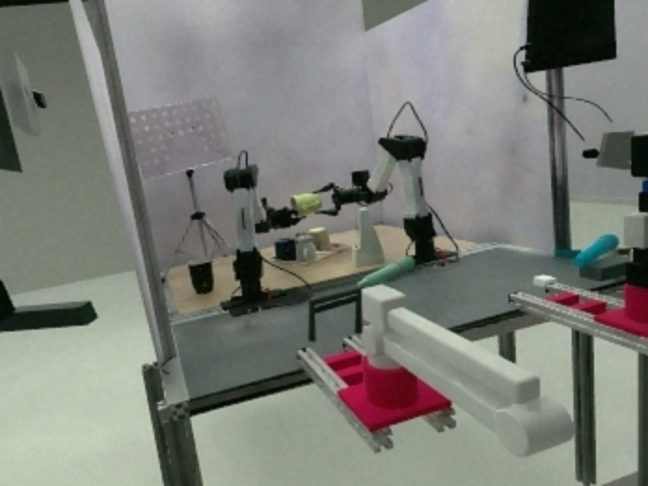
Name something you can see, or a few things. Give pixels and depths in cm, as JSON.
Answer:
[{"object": "white tapered block", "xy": [375, 256], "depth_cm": 161.2}]

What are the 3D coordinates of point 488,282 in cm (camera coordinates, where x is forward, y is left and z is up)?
(129.4, -43.4, -10.6)

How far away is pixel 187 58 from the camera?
1.900 metres

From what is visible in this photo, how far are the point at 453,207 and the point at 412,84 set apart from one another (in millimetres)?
547

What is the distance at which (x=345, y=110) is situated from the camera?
2238 millimetres

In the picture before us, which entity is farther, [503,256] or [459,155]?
[459,155]

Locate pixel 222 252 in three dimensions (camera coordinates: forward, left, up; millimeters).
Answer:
(2038, 473, -44)

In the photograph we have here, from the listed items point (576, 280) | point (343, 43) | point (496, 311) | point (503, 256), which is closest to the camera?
point (496, 311)

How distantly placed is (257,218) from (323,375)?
0.807 m

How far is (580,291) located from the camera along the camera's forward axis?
1.107 m

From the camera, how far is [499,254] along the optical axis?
5.080 ft

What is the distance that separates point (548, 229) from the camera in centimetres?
151.5

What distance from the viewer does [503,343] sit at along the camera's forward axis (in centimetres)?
172.6

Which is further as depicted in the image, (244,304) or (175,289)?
(175,289)

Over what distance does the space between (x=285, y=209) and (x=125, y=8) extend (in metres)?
1.098

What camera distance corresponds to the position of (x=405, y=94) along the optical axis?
2.023m

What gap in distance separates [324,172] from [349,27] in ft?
2.270

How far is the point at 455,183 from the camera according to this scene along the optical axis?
1.853 meters
